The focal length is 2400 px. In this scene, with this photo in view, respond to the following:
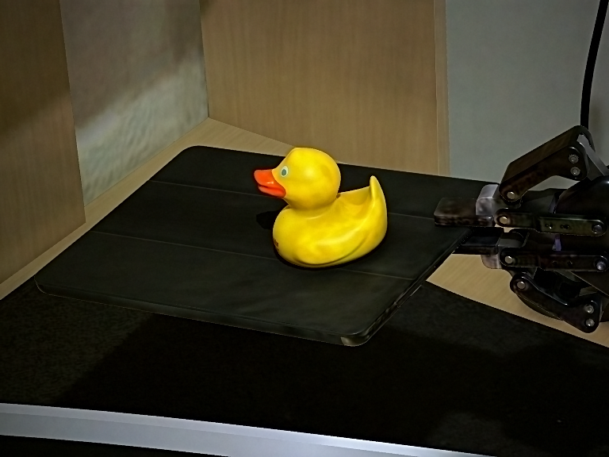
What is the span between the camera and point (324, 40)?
204.1cm

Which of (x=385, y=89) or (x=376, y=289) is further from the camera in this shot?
(x=385, y=89)

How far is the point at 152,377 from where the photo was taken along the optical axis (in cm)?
183.7

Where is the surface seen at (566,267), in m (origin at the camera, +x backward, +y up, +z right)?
(-1.433, -0.023, 0.156)

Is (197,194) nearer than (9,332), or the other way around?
(197,194)

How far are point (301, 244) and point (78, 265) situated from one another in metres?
0.16

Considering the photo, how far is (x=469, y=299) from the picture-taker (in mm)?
1941

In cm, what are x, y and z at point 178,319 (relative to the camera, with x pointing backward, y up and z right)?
(-189.9, -7.2, -9.9)

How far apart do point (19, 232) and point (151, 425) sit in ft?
3.47

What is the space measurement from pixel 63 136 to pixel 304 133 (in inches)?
9.37

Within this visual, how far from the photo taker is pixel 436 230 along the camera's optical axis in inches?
57.12

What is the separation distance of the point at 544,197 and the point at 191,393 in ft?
1.54

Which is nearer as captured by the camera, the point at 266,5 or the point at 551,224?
the point at 551,224

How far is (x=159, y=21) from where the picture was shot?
2.16m

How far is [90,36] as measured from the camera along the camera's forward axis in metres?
2.08

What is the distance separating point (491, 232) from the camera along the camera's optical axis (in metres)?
1.46

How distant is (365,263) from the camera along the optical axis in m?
1.44
